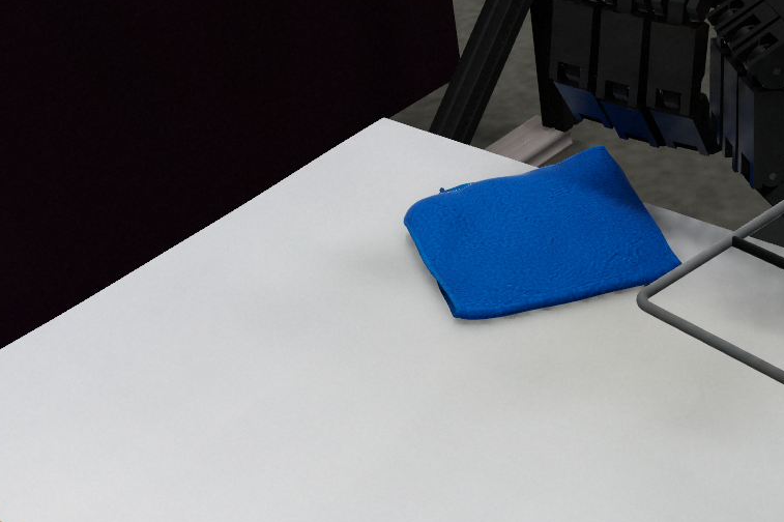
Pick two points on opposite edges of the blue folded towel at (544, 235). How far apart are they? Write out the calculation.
Actual size ~ 15.6 cm
Edge pixels: (426, 267), (646, 208)
Apparent size = sqrt((646 - 426)**2 + (267 - 208)**2) = 228 px
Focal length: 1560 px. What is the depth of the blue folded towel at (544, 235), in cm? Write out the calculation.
Distance from the camera = focal length * actual size / apparent size = 1560 * 15.6 / 228 = 106.7 cm
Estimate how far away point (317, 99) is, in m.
2.493
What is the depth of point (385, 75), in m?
2.574
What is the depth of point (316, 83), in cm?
248.1
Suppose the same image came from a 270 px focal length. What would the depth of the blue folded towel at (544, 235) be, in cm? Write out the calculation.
Distance from the camera = focal length * actual size / apparent size = 270 * 15.6 / 228 = 18.5 cm
